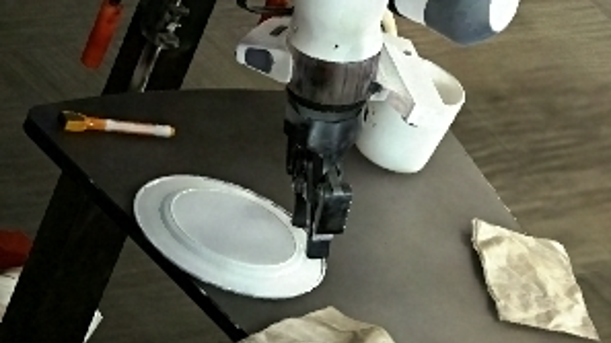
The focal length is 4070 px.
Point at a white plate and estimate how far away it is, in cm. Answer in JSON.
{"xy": [258, 259], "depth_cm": 378.1}
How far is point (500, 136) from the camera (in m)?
5.777
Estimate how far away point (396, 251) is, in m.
3.929
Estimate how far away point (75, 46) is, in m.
5.483
